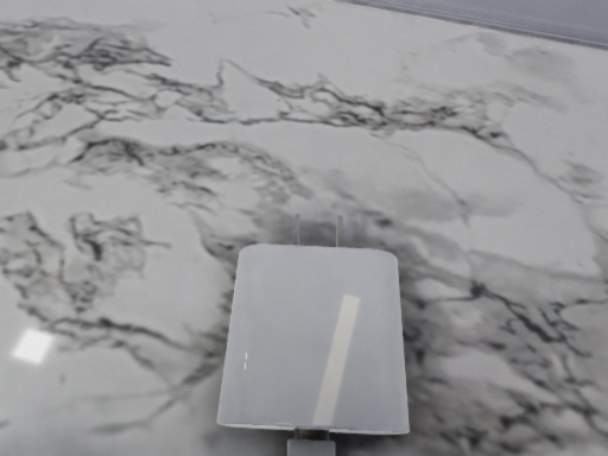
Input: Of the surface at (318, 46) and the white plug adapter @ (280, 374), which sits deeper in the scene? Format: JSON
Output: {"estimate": "surface at (318, 46)"}
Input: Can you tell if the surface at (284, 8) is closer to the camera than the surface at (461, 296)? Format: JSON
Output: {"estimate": false}
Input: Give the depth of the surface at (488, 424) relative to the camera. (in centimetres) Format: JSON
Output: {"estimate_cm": 10.8}
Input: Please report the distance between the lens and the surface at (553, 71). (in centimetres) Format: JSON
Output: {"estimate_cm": 17.5}
